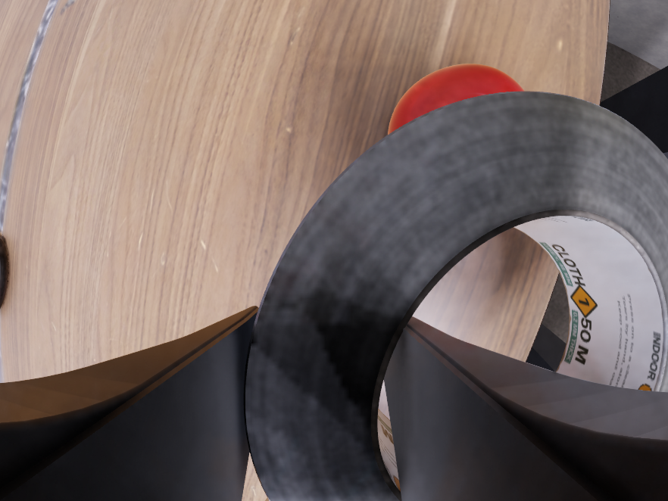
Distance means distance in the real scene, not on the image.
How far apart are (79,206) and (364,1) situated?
0.26m

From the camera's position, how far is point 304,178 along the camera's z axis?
0.774 feet

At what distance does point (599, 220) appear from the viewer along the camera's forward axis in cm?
7.2

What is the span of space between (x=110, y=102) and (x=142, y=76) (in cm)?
3.5

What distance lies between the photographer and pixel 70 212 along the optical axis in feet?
0.89

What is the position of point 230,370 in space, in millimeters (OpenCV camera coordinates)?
(-18, 21, 66)

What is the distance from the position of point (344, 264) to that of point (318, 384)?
0.077 feet

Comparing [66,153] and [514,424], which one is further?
[66,153]

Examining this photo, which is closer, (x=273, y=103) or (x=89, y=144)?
(x=273, y=103)

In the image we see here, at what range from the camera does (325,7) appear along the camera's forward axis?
22.3 centimetres

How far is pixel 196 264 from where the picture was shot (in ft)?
0.83

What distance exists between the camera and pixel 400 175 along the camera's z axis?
7.0 centimetres

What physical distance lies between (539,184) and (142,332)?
0.28 metres

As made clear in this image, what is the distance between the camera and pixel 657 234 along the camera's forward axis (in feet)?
0.24

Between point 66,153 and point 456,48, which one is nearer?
point 456,48

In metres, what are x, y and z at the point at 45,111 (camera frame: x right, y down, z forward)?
(-0.256, -0.123, 0.267)

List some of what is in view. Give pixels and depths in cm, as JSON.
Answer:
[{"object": "grey duct tape", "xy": [641, 257], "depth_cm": 7.4}]

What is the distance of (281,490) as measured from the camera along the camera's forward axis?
0.07 metres
